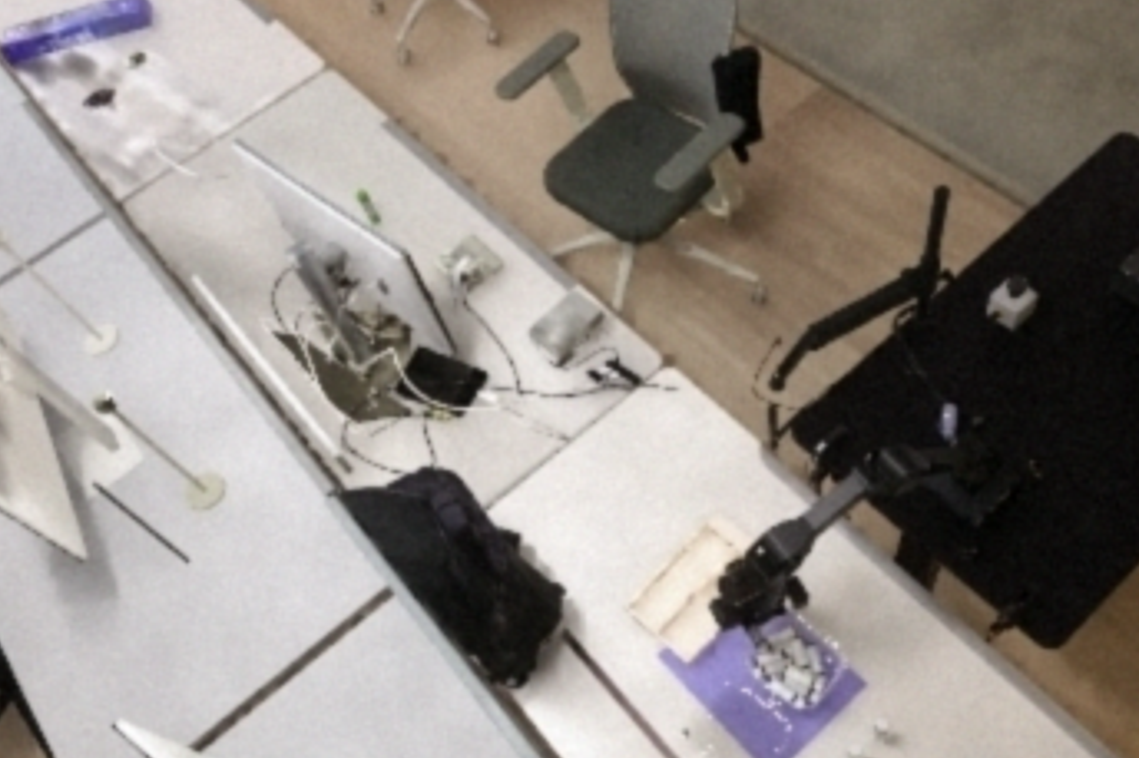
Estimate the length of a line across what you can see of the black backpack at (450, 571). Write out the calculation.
True size ≈ 19.3 cm
Opposite edges: (421, 598), (501, 526)
Apparent size = √((501 − 421)² + (598 − 526)²) = 108 px
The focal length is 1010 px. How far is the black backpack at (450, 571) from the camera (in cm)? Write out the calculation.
Distance = focal length × true size ÷ apparent size = 1010 × 19.3 ÷ 108 = 180.5 cm
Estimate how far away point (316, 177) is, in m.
2.926
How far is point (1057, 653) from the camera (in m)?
2.613
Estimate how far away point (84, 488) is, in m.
2.480
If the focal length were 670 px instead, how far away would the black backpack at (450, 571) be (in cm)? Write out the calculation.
Distance = focal length × true size ÷ apparent size = 670 × 19.3 ÷ 108 = 119.7 cm
